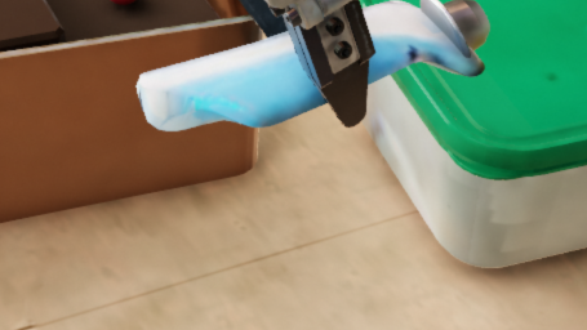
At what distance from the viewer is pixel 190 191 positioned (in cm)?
61.8

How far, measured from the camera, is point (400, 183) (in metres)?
0.629

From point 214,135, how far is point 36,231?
0.274 feet

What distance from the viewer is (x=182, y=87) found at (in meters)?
0.463

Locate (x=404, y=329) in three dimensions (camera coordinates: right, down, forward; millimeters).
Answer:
(42, 63, 563)

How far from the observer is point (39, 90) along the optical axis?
56.1cm

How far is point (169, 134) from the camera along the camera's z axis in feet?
1.965

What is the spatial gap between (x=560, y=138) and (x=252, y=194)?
0.137m

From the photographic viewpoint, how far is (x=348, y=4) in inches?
16.89

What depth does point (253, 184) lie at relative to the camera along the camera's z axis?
0.623m

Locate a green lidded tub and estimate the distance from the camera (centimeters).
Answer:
[440,187], 57.1 centimeters

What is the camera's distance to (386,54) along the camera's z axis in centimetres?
48.1

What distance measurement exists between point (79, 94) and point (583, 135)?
0.194 meters

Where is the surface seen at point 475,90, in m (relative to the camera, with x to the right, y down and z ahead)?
(0.070, -0.029, 0.570)
